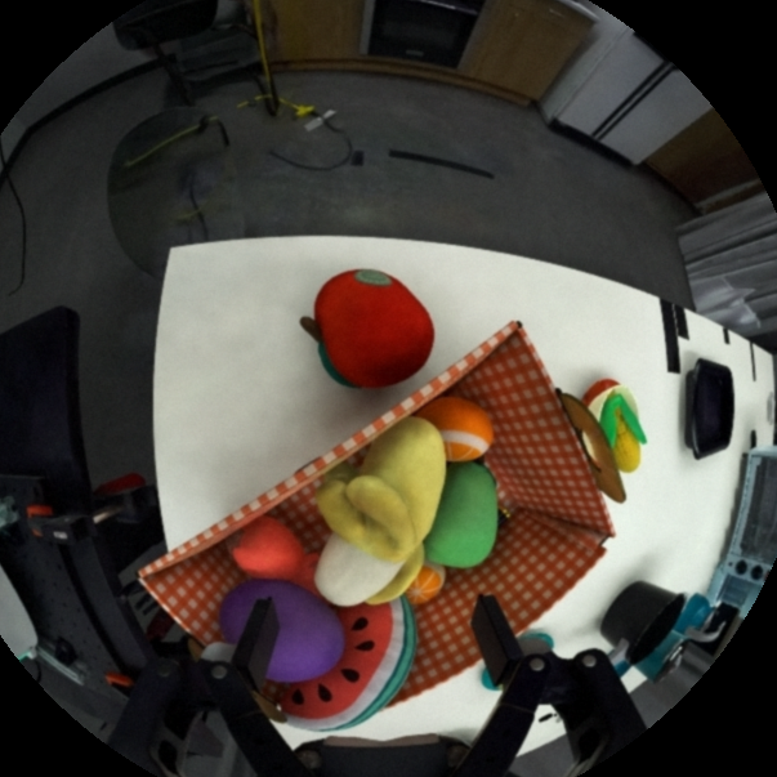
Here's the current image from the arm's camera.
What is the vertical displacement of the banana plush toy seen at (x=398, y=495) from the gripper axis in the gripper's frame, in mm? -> Up 43 millimeters.
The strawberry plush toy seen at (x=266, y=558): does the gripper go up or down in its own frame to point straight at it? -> Down.
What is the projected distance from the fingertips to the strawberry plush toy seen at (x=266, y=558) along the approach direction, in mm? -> 44 millimeters.
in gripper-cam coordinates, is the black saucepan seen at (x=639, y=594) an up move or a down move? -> Down.
